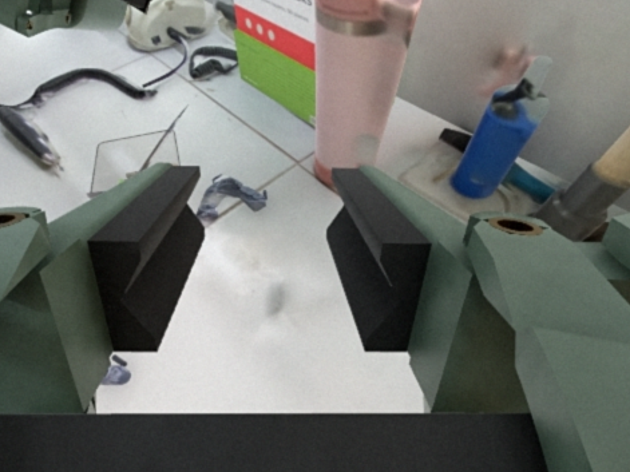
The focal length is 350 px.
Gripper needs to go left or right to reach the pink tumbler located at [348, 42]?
Should be right.

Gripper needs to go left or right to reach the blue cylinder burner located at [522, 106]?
Should be right.

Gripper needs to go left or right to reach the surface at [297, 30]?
Should be right.

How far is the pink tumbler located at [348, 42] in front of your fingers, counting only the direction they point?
The pink tumbler located at [348, 42] is 23.9 cm ahead.

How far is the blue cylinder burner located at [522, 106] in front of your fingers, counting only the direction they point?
24.4 cm from the fingertips.

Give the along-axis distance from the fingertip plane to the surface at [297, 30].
40.5 cm ahead.

